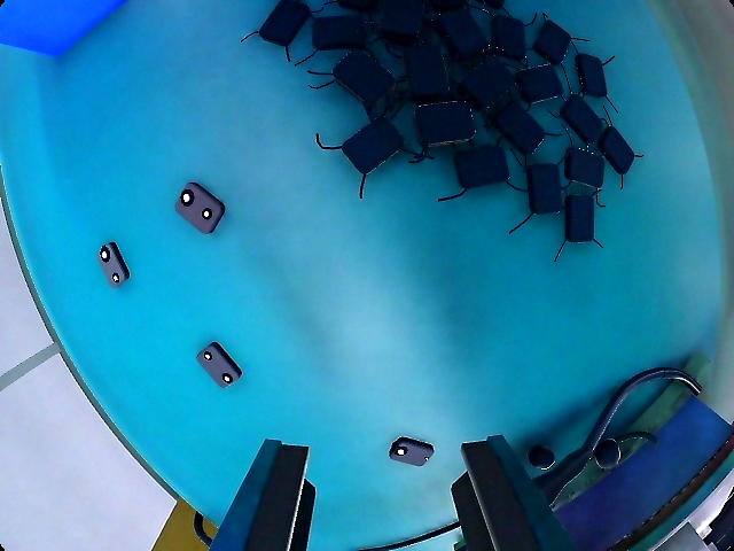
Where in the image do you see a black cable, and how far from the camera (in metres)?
(563, 472), 0.103 metres

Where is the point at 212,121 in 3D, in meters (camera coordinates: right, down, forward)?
(-0.056, -0.056, 0.095)

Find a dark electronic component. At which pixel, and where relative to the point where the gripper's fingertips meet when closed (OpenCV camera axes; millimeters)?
(428, 67), offset (15, -120, 9)

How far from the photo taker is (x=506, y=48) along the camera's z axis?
3.29 inches

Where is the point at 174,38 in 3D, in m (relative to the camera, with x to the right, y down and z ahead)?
(-0.078, -0.097, 0.085)

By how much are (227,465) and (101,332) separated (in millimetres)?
96

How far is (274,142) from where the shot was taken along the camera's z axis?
0.320ft

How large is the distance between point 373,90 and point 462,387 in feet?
0.379

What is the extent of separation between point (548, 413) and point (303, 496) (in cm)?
12.1

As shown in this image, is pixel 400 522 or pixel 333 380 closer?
pixel 333 380

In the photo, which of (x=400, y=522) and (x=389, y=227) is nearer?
(x=389, y=227)

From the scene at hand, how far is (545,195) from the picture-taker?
0.318 feet

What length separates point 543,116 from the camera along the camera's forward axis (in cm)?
9.3

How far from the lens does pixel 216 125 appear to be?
9.5 centimetres

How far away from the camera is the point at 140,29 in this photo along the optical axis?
0.082 metres

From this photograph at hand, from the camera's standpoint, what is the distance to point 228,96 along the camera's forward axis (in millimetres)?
93

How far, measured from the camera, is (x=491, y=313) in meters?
0.112

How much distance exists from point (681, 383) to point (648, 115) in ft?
0.503

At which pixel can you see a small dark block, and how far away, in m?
[400, 454], 0.123 m
